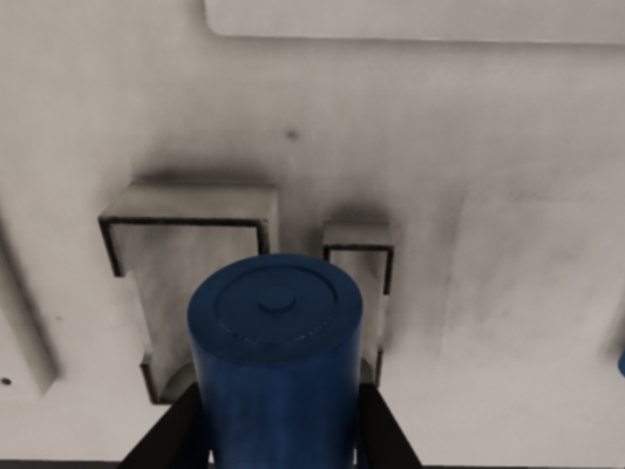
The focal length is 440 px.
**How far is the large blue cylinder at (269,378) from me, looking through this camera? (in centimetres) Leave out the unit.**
6.9

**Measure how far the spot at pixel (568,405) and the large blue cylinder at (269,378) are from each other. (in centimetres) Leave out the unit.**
14.5

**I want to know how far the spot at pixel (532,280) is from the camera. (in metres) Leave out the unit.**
0.134

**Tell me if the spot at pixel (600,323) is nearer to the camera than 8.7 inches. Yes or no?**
yes

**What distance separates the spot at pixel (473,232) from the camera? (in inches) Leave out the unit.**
5.0

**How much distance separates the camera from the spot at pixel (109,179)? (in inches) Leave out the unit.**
4.8

